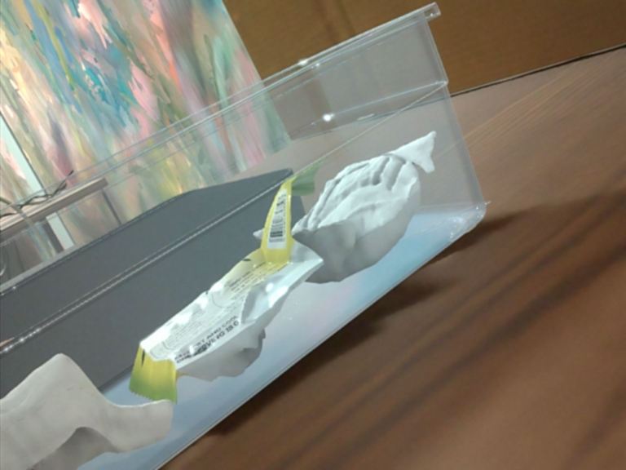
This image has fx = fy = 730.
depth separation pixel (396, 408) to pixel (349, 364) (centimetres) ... 4.4
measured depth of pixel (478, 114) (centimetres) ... 59.5
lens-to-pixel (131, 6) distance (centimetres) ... 139.6
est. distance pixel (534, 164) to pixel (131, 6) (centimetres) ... 117.1
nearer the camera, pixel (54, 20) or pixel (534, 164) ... pixel (534, 164)
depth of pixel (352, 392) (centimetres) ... 24.8
